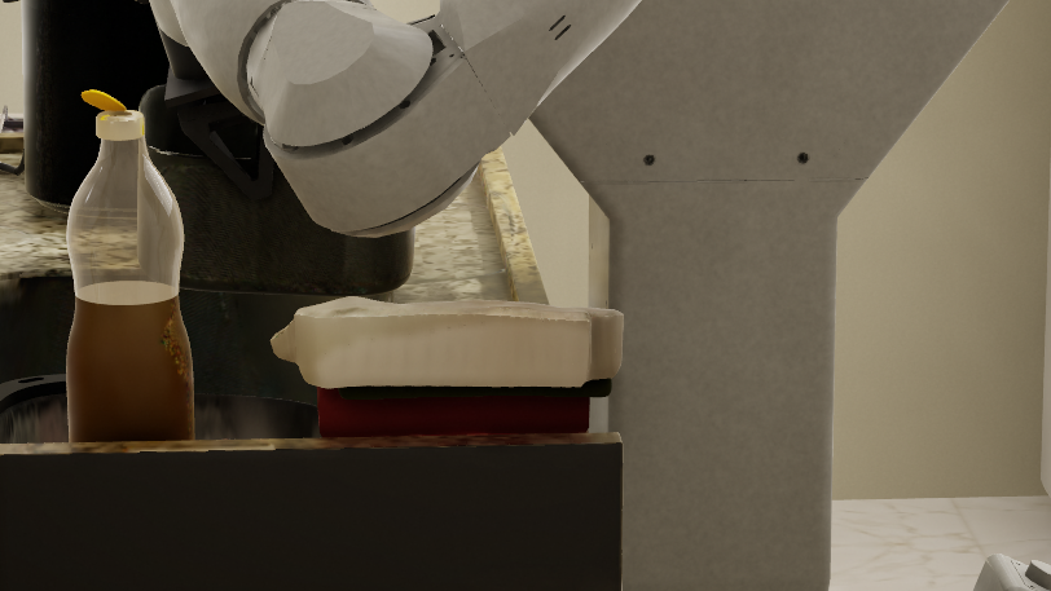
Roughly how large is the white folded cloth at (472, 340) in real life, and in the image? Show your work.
Real size ≈ 19.9 cm
Edges: (270, 343), (622, 339)
Size in the image = √((622 - 270)² + (343 - 339)²) = 352 px
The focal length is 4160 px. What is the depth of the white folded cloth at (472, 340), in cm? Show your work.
Distance = focal length · real size / size in the image = 4160 · 19.9 / 352 = 235.2 cm
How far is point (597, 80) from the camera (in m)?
2.787
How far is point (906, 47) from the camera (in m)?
2.803
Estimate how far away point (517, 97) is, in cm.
237.6
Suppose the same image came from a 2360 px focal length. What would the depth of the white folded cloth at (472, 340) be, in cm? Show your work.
Distance = focal length · real size / size in the image = 2360 · 19.9 / 352 = 133.4 cm
